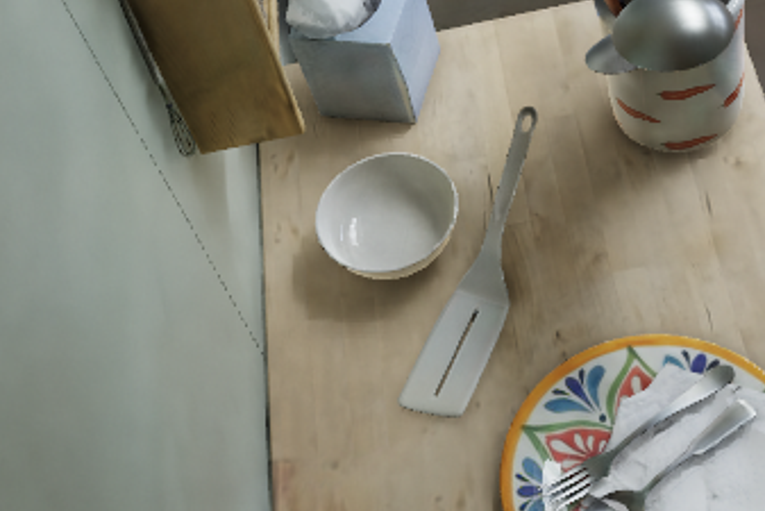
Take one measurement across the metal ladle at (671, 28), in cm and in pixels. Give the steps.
True size ≈ 9.6 cm
Endpoints: (613, 28), (735, 28)
Apparent size = 735 − 613 = 122 px
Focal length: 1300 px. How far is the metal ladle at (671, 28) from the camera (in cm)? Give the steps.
Distance from the camera = focal length × true size / apparent size = 1300 × 9.6 / 122 = 102.3 cm
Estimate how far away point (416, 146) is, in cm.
139.2
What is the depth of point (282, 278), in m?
1.319
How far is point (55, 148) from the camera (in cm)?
82.2
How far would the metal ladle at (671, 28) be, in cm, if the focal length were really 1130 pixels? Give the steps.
Distance from the camera = focal length × true size / apparent size = 1130 × 9.6 / 122 = 88.9 cm
